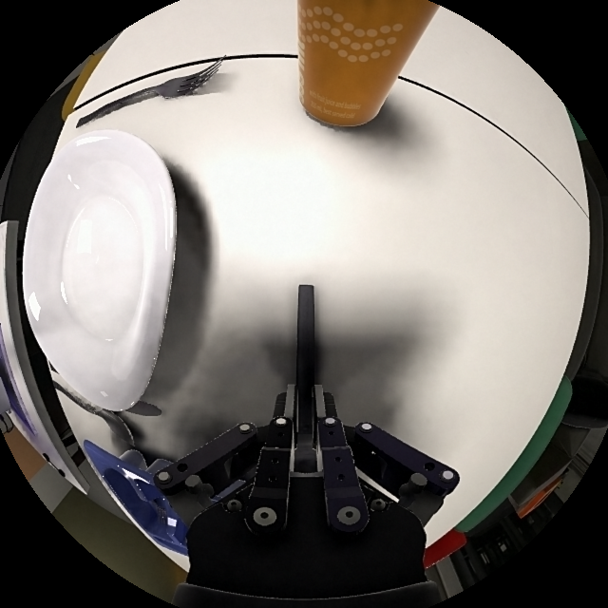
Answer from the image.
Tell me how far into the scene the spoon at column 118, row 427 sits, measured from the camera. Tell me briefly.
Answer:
That's 166 mm.
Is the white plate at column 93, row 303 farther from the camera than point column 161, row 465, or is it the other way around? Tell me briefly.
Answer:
It would be point column 161, row 465.
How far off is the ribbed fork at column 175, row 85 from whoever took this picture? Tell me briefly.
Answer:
About 102 mm.
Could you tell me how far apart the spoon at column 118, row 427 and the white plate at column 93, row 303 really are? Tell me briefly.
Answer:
About 145 mm, straight-line.
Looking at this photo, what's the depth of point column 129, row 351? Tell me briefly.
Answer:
About 122 mm from the camera.
